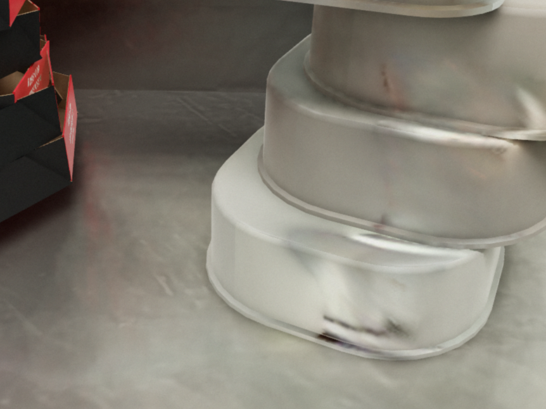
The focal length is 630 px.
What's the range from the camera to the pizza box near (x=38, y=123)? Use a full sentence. The z-distance from the camera to the pizza box near (x=38, y=123) is 44.9 centimetres.
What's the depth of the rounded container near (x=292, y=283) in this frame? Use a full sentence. The rounded container near (x=292, y=283) appears at a camera distance of 37.7 centimetres.
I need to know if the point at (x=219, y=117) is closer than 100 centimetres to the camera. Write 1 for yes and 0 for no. 1
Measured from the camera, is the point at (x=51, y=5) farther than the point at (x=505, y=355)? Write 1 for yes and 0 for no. 1
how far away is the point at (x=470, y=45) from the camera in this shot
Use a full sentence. In camera coordinates, the point at (x=470, y=45) has a depth of 31.7 centimetres.
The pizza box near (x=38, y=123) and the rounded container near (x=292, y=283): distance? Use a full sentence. In the real scene, the pizza box near (x=38, y=123) and the rounded container near (x=292, y=283) are separated by 22.0 centimetres, point to point.
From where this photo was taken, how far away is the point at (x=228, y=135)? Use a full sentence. The point at (x=228, y=135) is at a depth of 60.9 centimetres.
